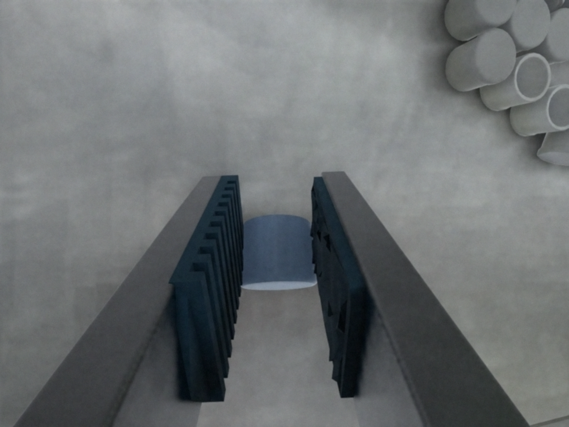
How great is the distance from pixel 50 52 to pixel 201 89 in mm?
49

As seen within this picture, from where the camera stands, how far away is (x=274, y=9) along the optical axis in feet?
0.376

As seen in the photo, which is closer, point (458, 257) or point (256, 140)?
point (256, 140)

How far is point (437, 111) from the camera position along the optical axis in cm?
13.6

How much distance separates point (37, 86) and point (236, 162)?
2.78 inches

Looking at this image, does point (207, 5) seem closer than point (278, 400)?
Yes

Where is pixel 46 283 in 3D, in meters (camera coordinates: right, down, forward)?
(-0.087, 0.026, 0.111)

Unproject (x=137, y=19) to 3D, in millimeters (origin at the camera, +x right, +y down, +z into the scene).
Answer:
(-51, -68, 105)

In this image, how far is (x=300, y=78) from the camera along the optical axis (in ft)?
0.395

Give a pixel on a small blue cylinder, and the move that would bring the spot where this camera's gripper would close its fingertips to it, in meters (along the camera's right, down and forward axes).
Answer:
[289, 248], offset (0.004, 0.007, -0.006)

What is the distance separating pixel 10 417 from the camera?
11.4 centimetres

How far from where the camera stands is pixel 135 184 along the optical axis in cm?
11.3

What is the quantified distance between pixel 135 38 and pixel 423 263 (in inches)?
5.98

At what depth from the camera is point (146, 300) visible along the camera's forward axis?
0.113 ft

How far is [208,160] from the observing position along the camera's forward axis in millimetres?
117

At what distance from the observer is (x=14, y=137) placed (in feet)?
0.336

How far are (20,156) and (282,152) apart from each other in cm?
9.2

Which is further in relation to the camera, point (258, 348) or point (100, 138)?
point (258, 348)
